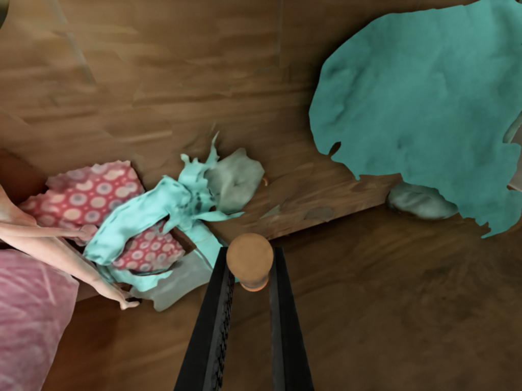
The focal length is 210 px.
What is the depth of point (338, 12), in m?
0.15
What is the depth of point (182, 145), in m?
0.17
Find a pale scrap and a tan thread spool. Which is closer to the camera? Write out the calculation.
Pale scrap: pixel (237, 174), depth: about 18.7 cm
Tan thread spool: pixel (254, 266), depth: about 8.8 cm
Compare the depths: 8.8 < 18.7
Closer: tan thread spool
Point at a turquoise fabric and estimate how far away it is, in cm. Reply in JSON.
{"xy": [411, 74], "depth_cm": 18.7}
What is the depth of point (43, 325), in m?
0.16
